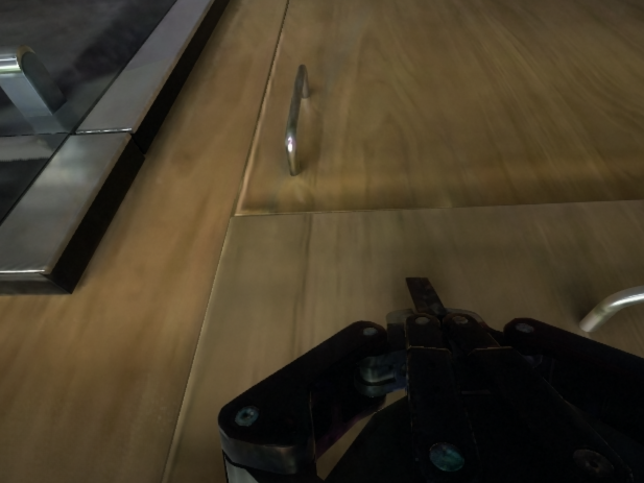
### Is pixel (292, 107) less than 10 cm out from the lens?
No

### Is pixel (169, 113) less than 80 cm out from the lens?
Yes

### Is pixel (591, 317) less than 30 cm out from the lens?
Yes

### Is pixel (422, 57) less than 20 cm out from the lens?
No

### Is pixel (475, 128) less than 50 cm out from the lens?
Yes

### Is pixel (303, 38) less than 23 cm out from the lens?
No

